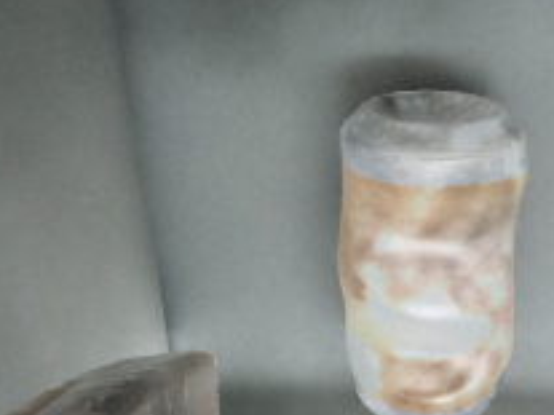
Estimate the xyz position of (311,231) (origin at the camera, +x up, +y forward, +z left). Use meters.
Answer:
(-0.010, 0.240, -0.018)

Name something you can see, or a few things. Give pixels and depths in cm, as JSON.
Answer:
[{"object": "dented can", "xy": [421, 151], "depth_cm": 15.6}]

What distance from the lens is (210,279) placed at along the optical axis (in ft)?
0.852

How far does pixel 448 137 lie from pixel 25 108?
0.116 meters

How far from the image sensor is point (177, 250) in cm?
25.7

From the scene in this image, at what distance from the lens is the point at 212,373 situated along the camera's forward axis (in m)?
0.091

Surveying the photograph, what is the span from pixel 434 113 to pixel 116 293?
133mm

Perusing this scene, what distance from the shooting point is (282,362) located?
0.888 ft

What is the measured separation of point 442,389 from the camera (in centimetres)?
18.8

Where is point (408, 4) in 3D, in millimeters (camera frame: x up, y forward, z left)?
(72, 195, -49)

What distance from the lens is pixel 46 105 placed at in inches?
7.20

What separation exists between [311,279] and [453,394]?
82mm

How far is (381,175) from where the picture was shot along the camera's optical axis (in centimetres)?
16.5

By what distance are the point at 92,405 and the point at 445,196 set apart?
0.121 metres

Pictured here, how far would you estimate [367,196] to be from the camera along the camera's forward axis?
17.3 centimetres
